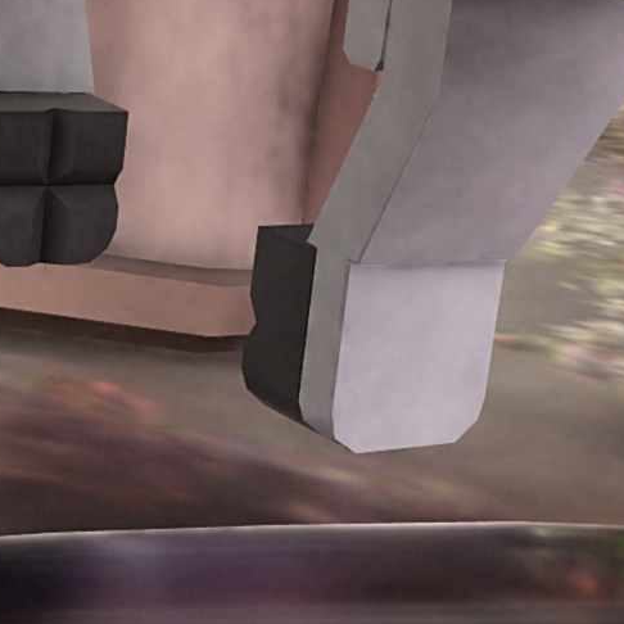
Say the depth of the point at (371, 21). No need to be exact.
22 cm
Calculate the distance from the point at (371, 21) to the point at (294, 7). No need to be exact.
17 cm
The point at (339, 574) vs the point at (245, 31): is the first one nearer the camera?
yes
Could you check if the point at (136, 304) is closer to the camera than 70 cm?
yes
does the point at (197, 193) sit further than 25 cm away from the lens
yes
